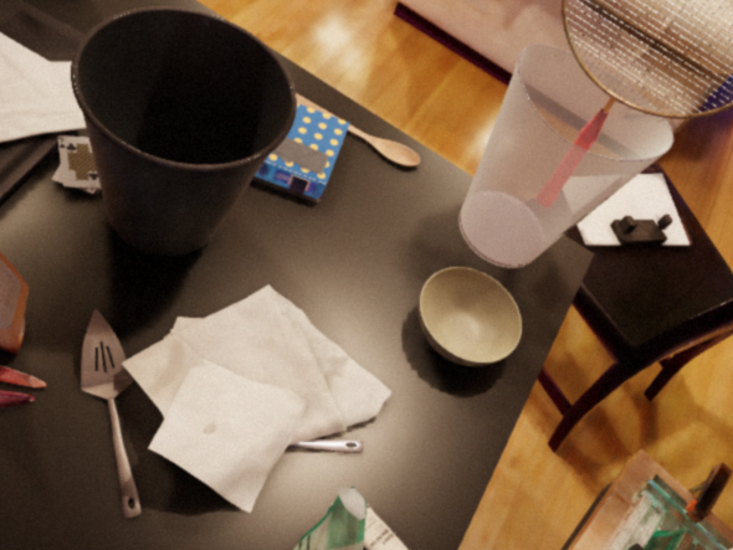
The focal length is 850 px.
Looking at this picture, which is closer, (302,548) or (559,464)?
(302,548)

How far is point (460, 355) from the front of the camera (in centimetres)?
128.7

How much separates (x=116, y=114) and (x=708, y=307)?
1.408 m

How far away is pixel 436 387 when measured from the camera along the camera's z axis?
1262mm

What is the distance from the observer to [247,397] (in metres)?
1.123

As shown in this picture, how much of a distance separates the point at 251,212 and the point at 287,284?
13.8cm

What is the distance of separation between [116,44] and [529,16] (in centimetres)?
183.3

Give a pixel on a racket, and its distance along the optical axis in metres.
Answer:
(594,128), 1.223 metres

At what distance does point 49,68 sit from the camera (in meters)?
1.296

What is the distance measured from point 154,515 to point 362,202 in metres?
0.605

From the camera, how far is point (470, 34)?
2.805 metres

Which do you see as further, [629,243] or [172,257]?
[629,243]

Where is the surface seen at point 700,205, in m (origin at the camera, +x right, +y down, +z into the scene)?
(1.131, -0.236, 2.860)

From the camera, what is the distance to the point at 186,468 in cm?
102.9

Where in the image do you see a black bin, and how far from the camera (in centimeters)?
(221, 99), 122.9 centimeters

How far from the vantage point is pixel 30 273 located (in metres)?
1.167

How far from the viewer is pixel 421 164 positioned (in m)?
1.502

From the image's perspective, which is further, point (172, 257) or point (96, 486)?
point (172, 257)

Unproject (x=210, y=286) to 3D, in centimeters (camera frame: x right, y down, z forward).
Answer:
(-22.6, 1.6, 124.1)
